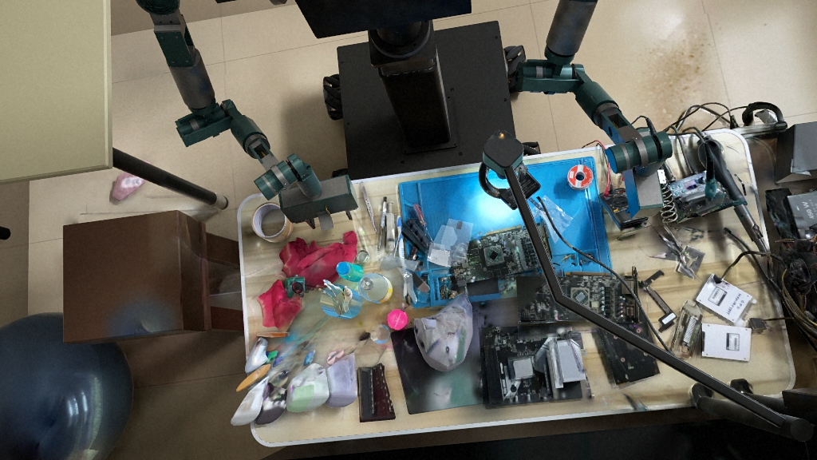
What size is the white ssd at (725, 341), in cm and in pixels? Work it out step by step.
Real span ≈ 10.0 cm
Opposite edges: (701, 339), (750, 344)
Apparent span = √((750 - 701)² + (344 - 339)²) = 49 px
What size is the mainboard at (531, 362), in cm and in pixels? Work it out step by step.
Real span ≈ 20.9 cm
Opposite edges: (485, 367), (582, 358)
Apparent span = √((582 - 485)² + (367 - 358)²) = 97 px
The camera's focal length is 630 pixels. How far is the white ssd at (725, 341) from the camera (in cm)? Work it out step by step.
Distance = focal length · real span / apparent span = 630 · 10.0 / 49 = 128.6 cm
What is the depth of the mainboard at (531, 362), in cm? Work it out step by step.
Distance = focal length · real span / apparent span = 630 · 20.9 / 97 = 135.7 cm
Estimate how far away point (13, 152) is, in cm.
164.7
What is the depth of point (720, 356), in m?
1.336
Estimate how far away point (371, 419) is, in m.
1.404
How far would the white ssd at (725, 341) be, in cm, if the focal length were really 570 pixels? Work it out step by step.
Distance = focal length · real span / apparent span = 570 · 10.0 / 49 = 116.3 cm
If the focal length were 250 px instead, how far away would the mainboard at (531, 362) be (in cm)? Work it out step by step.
Distance = focal length · real span / apparent span = 250 · 20.9 / 97 = 53.9 cm
